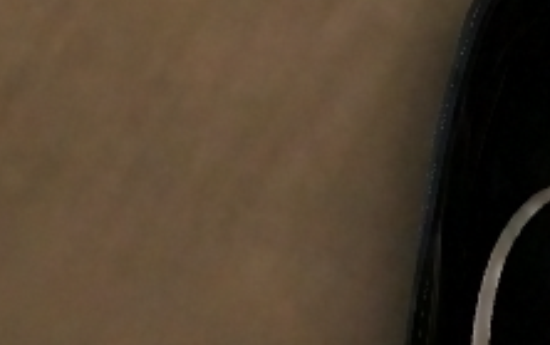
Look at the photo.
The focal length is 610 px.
Input: I'd like the distance from the camera to pixel [154, 1]. I need it in centimetres. A rough figure will do. Tell me briefly.
Output: Pixel [154, 1] lies at roughly 13 cm from the camera.
Input: Distance from pixel [377, 48] to pixel [469, 45]? I need it in centimetres. A rough figure will do. Tell me briefly.
Output: The vector from pixel [469, 45] to pixel [377, 48] has a length of 3 cm.
Input: Distance from camera: which is greater, pixel [469, 45] or pixel [80, 264]? Tell me briefly.
Output: Of pixel [469, 45] and pixel [80, 264], the one sitting further away is pixel [80, 264].
Input: Estimate how far from the lens pixel [360, 222] is. I need it in centimetres. A rough figure will do. Tell me briefly.
Output: Pixel [360, 222] has a depth from the camera of 13 cm.
Input: distance from camera to pixel [8, 70]? I need it in centimetres. A rough figure will do. Tell me briefly.
Output: Pixel [8, 70] lies at roughly 13 cm from the camera.
Input: How far into the scene is pixel [310, 313], counting from the camera? I need it in centimetres. A rough figure will do. Tell me briefly.
Output: The depth of pixel [310, 313] is 13 cm.
